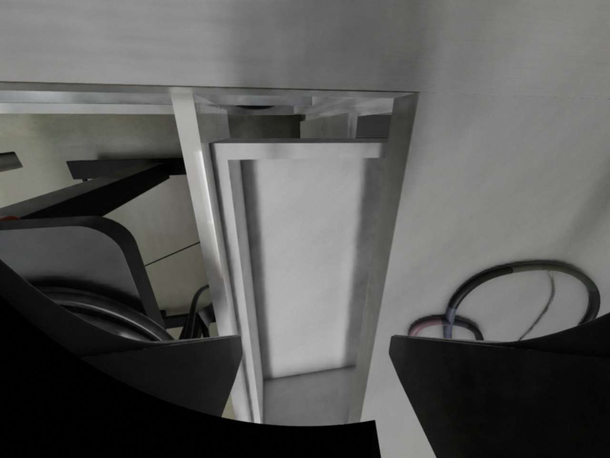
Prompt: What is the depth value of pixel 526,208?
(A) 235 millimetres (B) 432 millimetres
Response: A

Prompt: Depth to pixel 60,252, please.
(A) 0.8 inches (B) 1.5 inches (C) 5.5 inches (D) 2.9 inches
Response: C

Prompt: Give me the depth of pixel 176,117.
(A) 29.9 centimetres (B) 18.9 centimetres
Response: B

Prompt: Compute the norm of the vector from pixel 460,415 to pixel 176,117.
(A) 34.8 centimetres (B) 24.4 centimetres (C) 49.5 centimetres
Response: B

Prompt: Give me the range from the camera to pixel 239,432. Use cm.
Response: 1.4 centimetres

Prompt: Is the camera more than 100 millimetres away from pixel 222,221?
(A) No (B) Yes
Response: B

